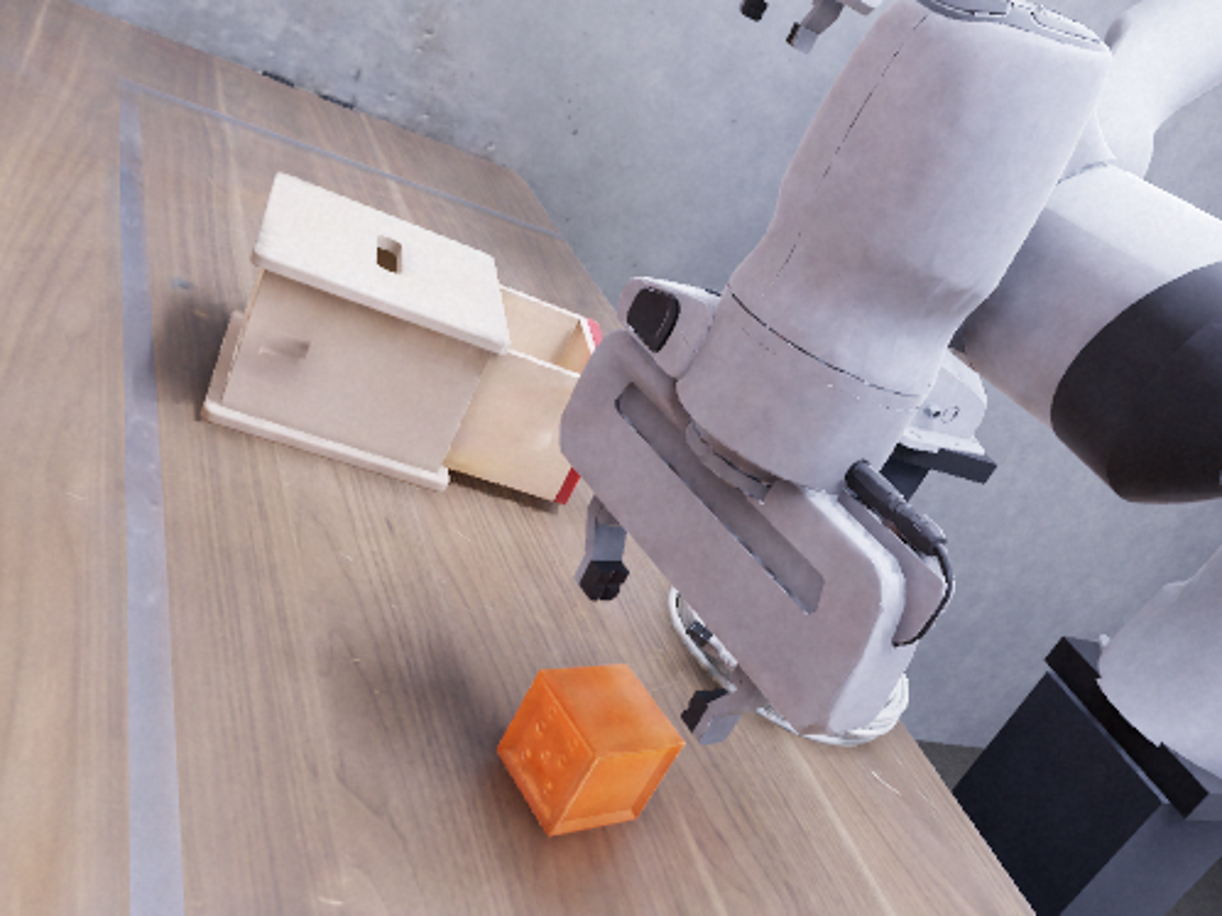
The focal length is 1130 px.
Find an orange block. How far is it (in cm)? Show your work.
Position in the image: (586, 723)
Edge pixels: (523, 793), (651, 697)
Apparent size = √((651 - 523)² + (793 - 697)²) = 160 px
Physical size ≈ 7.3 cm
Distance from the camera = focal length × physical size / apparent size = 1130 × 7.3 / 160 = 51.6 cm
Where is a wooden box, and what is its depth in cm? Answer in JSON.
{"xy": [412, 375], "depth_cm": 66.9}
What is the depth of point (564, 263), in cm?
124.7
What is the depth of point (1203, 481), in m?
0.392
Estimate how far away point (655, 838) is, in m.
0.535
